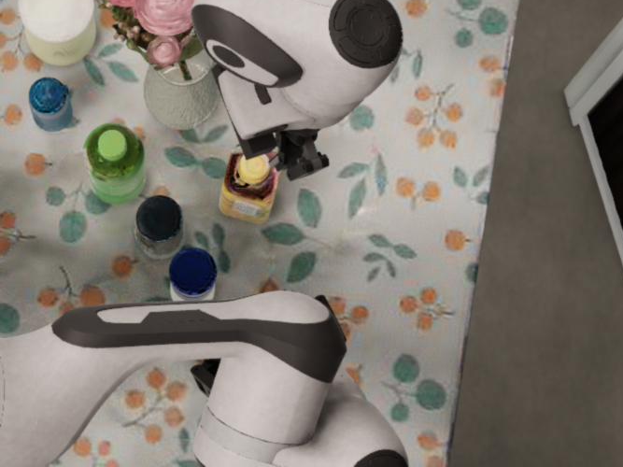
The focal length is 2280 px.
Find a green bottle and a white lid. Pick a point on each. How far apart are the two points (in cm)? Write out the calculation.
Green bottle: at (120, 176), depth ≈ 235.3 cm
White lid: at (63, 0), depth ≈ 242.3 cm
Gap across the image ≈ 20.0 cm
Depth gap = 242.3 − 235.3 = 7.0 cm
Distance = √(gap across the image² + depth gap²) = √(20.0² + 7.0²) = 21.2 cm
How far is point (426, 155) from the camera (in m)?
2.55
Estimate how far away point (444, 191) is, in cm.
254.9
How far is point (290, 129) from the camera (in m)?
2.08
